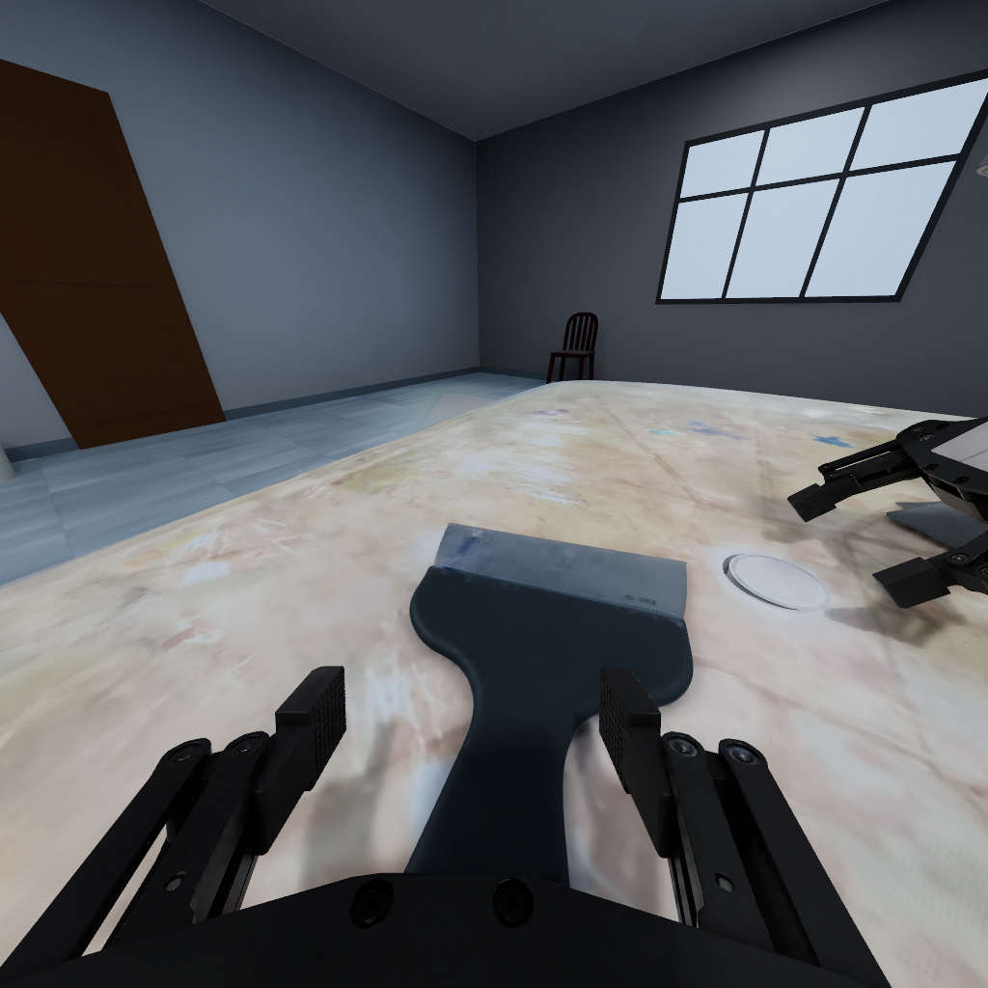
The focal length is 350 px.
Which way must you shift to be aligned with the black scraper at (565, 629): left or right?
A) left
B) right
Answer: B
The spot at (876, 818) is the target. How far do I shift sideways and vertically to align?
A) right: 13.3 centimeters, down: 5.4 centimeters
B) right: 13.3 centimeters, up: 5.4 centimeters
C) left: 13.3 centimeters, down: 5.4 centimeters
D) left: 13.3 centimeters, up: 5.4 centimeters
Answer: A
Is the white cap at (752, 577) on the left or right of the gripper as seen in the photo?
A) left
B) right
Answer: B
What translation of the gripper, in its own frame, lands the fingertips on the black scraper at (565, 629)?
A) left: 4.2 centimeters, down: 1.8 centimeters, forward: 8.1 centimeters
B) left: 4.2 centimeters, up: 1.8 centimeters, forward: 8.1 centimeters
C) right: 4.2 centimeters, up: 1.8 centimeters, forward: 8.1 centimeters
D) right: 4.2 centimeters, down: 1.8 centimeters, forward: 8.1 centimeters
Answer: D
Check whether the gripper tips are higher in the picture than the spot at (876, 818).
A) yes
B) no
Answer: A
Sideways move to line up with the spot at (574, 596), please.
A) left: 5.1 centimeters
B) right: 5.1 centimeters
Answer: B
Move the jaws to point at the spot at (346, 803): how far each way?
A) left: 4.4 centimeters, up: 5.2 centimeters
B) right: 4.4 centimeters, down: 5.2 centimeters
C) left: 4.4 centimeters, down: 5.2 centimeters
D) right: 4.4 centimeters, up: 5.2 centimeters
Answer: C
